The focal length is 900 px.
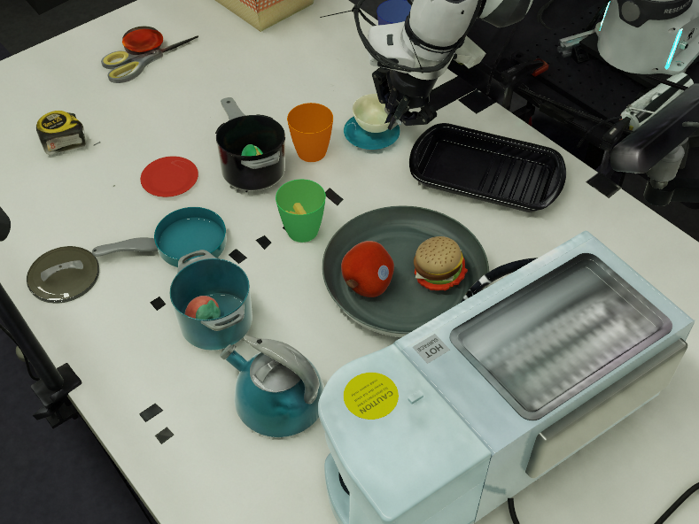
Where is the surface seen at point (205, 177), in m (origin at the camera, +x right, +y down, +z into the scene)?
(-0.246, -0.145, 1.527)

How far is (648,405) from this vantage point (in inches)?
48.77

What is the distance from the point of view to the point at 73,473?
202.0 centimetres

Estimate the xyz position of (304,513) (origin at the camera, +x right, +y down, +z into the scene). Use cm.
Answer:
(-5.7, 32.1, 113.6)

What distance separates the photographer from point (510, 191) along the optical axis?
1.498 metres

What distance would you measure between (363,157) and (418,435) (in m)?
0.693

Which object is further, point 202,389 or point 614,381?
point 202,389

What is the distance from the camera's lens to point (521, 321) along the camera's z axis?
109.1 cm

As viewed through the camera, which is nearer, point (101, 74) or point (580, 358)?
point (580, 358)

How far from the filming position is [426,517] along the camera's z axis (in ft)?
3.188

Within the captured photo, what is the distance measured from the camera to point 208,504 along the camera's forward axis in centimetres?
114.3

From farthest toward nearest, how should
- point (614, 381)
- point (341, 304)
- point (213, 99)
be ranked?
1. point (213, 99)
2. point (341, 304)
3. point (614, 381)

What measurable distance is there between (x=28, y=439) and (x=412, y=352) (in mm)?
1351

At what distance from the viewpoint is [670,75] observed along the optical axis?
1.595m

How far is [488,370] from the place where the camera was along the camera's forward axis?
1045 millimetres

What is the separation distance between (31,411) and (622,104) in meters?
1.494

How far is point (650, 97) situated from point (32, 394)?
5.065 feet
